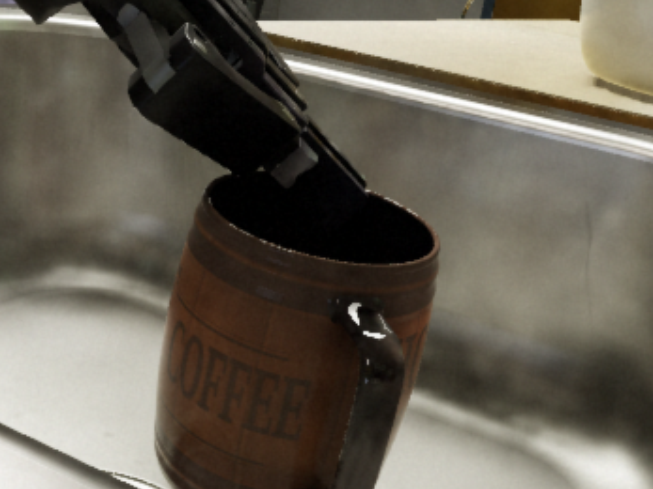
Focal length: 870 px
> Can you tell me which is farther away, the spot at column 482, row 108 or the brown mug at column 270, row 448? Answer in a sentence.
The spot at column 482, row 108 is the more distant one.
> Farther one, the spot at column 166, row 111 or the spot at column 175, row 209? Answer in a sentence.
That would be the spot at column 175, row 209.
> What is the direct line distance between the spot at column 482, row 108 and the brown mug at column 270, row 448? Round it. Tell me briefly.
~9 inches
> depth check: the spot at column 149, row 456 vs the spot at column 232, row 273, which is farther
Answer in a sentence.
The spot at column 149, row 456 sits farther back.
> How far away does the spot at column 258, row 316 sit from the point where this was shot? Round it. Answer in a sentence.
It's 11 inches away.
